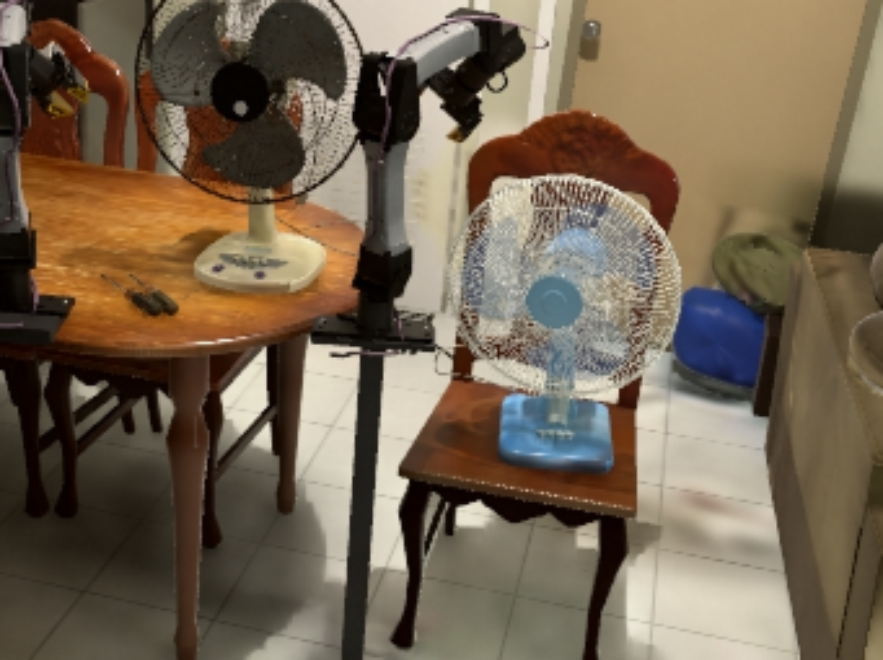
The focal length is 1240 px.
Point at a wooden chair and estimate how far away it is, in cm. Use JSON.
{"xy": [457, 467], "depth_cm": 236.6}
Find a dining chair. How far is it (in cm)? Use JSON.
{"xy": [151, 381], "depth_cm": 268.9}
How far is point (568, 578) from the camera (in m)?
2.788
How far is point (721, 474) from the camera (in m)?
3.258
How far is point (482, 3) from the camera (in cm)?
372.2
